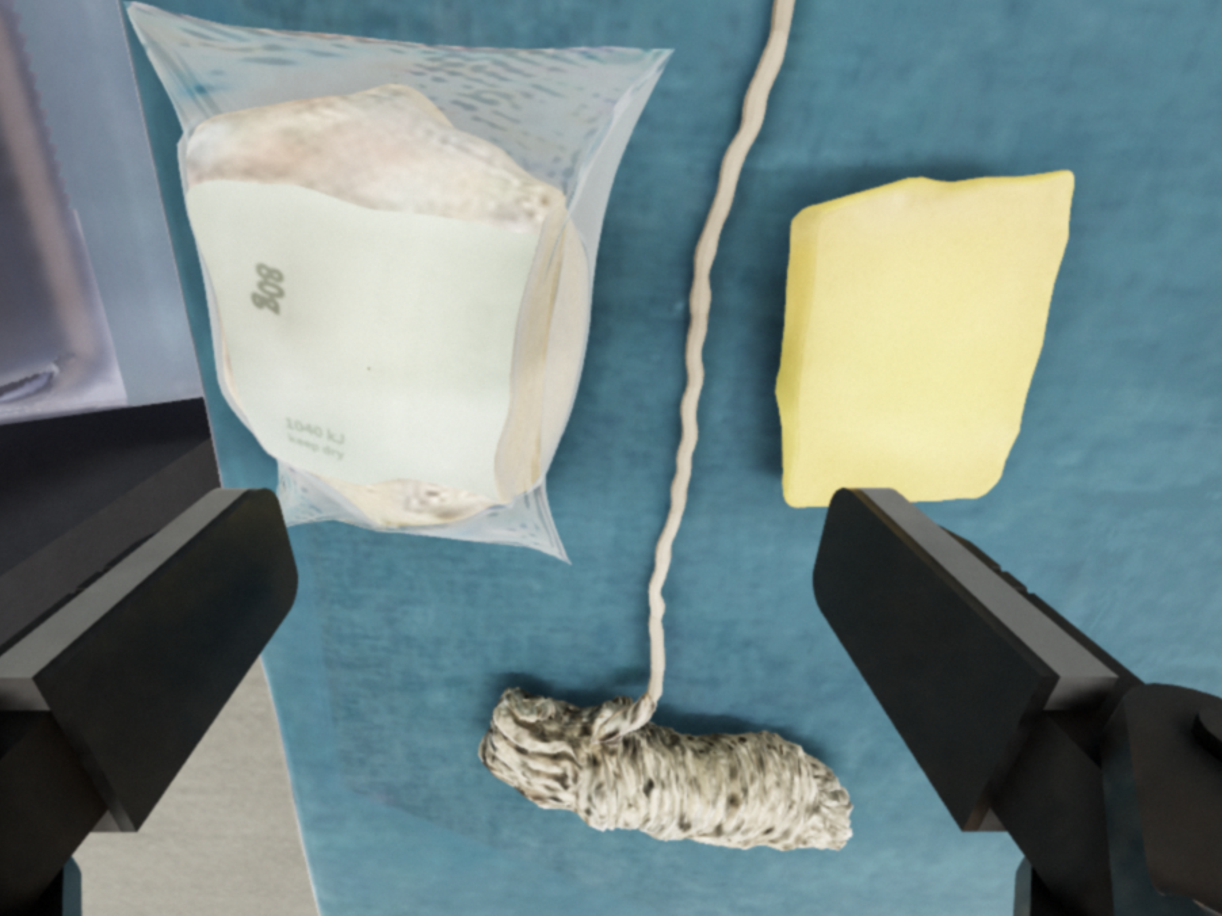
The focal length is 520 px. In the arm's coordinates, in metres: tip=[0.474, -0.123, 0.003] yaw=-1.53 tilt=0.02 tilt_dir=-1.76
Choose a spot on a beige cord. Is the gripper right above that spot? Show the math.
Beige cord: pixel (663, 552)
Going straight down, the gripper lands at: (555, 390)
Offset right in the image ≈ 0.041 m
Offset up in the image ≈ -0.073 m
Image right, in the arm's axes = (cos(yaw), sin(yaw)) = (cos(-1.53), sin(-1.53)) = (0.041, -0.999)
Image up, in the arm's axes = (-sin(yaw), cos(yaw)) = (0.999, 0.041)
Move = offset right * image right + offset up * image up = 0.041 * (0.041, -0.999) + (-0.073) * (0.999, 0.041) = (-0.071, -0.044) m
Target = tip + move = (0.474, -0.123) + (-0.071, -0.044) = (0.403, -0.167) m
Distance to move = sqrt((-0.071)^2 + (-0.044)^2) = 0.084 m
Lined up (within 0.02 m)? 0.084 >= 0.02, so no
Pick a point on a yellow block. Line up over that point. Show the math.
Yellow block: pixel (883, 267)
Going straight down, the gripper lands at: (555, 390)
Offset right in the image ≈ 0.085 m
Offset up in the image ≈ 0.034 m
Image right, in the arm's axes = (cos(yaw), sin(yaw)) = (cos(-1.53), sin(-1.53)) = (0.041, -0.999)
Image up, in the arm's axes = (-sin(yaw), cos(yaw)) = (0.999, 0.041)
Move = offset right * image right + offset up * image up = 0.085 * (0.041, -0.999) + 0.034 * (0.999, 0.041) = (0.037, -0.084) m
Target = tip + move = (0.474, -0.123) + (0.037, -0.084) = (0.511, -0.207) m
Distance to move = sqrt(0.037^2 + (-0.084)^2) = 0.092 m
Already lined up (within 0.02 m)? 0.092 >= 0.02, so no
